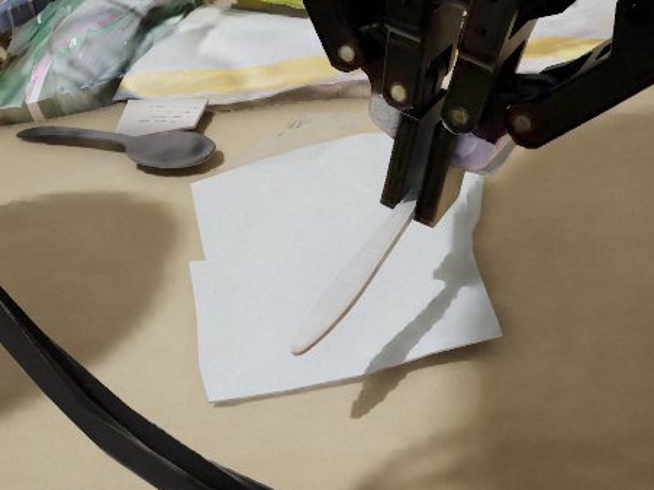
What depth does the camera see the spot at <186, 309> at?
Answer: around 0.330m
Can you tell me whether the dark grey spoon at <193, 144> or the utensil at <366, 268> is closer to the camera?
Answer: the utensil
please estimate depth for the spot at <606, 92>
Answer: around 0.231m
Let me check the distance from the utensil at <366, 268> to the dark grey spoon at <193, 144>.
Answer: around 0.197m
The spot at <90, 280>: less than 0.2m from camera?
Answer: no
farther from camera: the spot at <132, 138> than the spot at <290, 428>?
Answer: yes
Now determine: the spot at <48, 132> or the spot at <427, 424>, which is farther from the camera?
Answer: the spot at <48, 132>
distance from the spot at <186, 309> to the spot at <90, 280>?
Answer: around 0.050m
